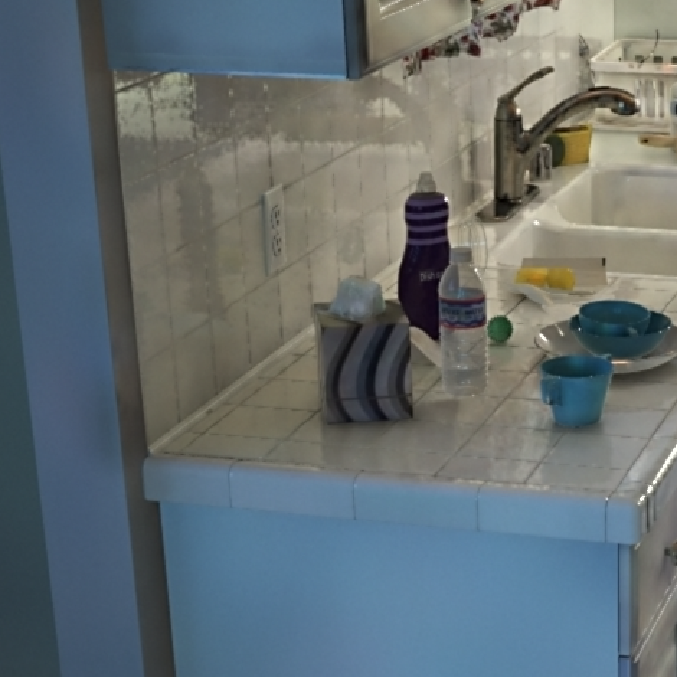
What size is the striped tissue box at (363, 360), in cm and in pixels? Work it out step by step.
Physical size ≈ 18.8 cm
Endpoints: (358, 275), (367, 421)
Apparent size = √((367 − 358)² + (421 − 275)²) = 146 px
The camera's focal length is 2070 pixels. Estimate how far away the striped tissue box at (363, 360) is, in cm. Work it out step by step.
Distance = focal length × physical size / apparent size = 2070 × 18.8 / 146 = 266.5 cm
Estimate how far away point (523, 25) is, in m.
3.942
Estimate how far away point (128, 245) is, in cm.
245.7
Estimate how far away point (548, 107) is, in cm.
415.7
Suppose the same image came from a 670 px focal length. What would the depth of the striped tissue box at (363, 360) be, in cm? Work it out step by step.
Distance = focal length × physical size / apparent size = 670 × 18.8 / 146 = 86.3 cm
